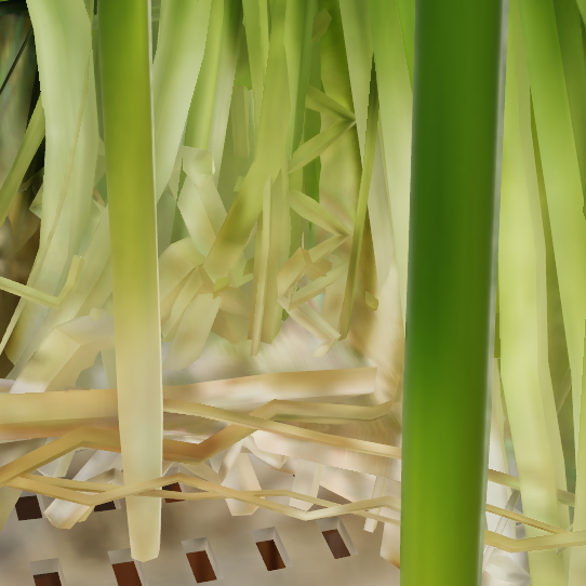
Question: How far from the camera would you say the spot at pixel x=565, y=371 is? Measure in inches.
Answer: ~5.6 in

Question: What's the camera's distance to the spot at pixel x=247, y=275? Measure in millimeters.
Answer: ~167 mm

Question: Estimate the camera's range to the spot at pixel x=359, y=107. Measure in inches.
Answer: ~6.1 in

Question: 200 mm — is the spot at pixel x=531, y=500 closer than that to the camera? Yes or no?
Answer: yes

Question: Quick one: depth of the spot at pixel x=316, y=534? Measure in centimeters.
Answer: ~19.1 cm

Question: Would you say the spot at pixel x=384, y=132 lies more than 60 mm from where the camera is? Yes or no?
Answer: yes

